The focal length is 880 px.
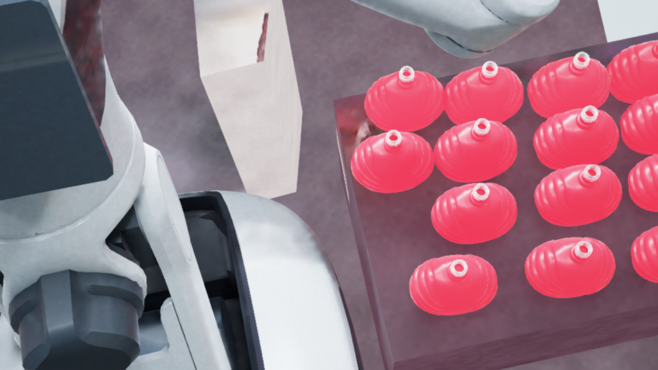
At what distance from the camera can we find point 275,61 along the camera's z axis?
4.919ft

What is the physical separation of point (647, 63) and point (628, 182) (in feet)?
0.639

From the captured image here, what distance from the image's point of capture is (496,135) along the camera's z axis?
1.384 metres

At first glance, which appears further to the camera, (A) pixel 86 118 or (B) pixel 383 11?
(B) pixel 383 11

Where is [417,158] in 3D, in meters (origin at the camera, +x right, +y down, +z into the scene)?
(0.141, -0.042, 1.398)

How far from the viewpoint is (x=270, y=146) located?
1.657 meters

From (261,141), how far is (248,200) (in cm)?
12.3

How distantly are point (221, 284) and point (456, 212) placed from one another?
1.666 ft

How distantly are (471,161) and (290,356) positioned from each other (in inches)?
16.99

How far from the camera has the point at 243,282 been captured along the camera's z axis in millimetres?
1484

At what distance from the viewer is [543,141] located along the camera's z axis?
1.426 meters

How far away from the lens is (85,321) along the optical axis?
92.2cm

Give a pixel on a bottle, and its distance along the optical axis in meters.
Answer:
[458, 289], 1.304 meters

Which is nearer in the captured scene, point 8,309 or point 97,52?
point 97,52

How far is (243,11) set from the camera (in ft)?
4.569

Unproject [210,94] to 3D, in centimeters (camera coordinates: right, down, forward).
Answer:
(-19.1, -14.7, 141.2)

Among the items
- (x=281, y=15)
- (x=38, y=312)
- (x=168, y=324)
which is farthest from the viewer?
(x=281, y=15)

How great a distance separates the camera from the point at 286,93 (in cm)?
167.0
